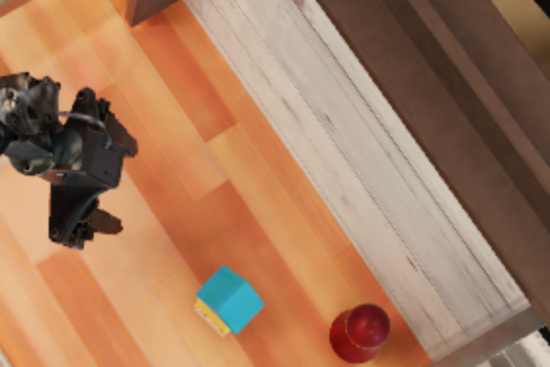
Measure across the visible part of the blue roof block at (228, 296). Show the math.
Actual span ~ 3.9 cm
Opposite edges: (210, 278), (251, 319)
Span in the image = sqrt((251 - 210)**2 + (319 - 278)**2) = 58 px
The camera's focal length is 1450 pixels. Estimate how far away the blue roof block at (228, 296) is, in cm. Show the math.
Depth = focal length * actual span / span in the image = 1450 * 3.9 / 58 = 97.5 cm
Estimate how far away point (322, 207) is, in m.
1.068
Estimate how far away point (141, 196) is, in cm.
105.1
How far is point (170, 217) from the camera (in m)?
1.049
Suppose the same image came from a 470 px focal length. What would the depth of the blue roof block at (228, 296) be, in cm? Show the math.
Depth = focal length * actual span / span in the image = 470 * 3.9 / 58 = 31.6 cm
